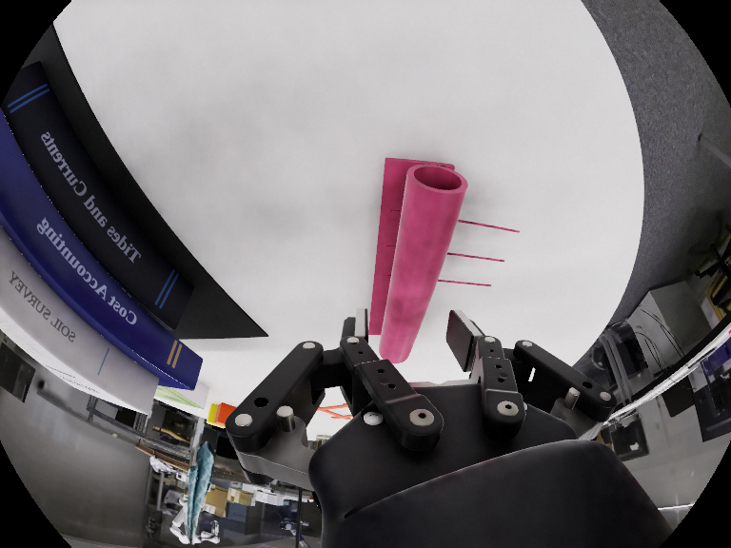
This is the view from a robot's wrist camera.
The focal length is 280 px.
Give the depth of the dark blue book at [163, 280] relative to the camera. Give it in millimeters. 174 millimeters.
i need the depth for the black mat at [197, 321]
Give it in millimeters. 254 millimeters.
How far apart are the white book at [78, 361] and the dark blue book at [163, 280] in real space, point to point, in millimeters? 93 millimeters.
What is the depth value of the spot at pixel [69, 349], in millimeters? 99 millimeters.
